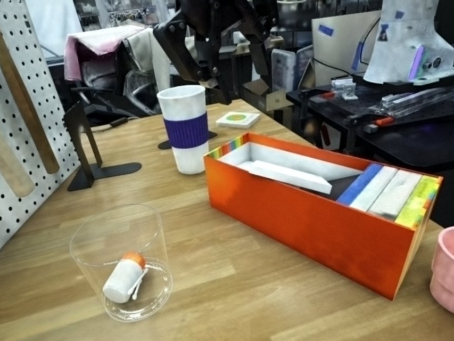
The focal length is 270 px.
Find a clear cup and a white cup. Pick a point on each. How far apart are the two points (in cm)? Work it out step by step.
Clear cup: at (116, 228), depth ~ 32.4 cm
White cup: at (179, 101), depth ~ 46.7 cm
Offset across the image ~ 19.6 cm
Depth offset = 46.7 - 32.4 = 14.3 cm
Straight-line distance = sqrt(offset across the image**2 + depth offset**2) = sqrt(19.6**2 + 14.3**2) = 24.3 cm
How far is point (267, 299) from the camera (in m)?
0.29
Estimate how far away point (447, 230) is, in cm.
26.2
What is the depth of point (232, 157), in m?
0.45
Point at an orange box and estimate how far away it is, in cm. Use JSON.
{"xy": [382, 253], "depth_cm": 26.0}
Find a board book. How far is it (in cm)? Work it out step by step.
Pixel: (267, 170)
Edges: (250, 165), (331, 187)
Apparent span = sqrt((331 - 250)**2 + (187 - 165)**2) = 84 px
Physical span ~ 9.5 cm
Distance from the camera = focal length * physical span / apparent span = 270 * 9.5 / 84 = 30.5 cm
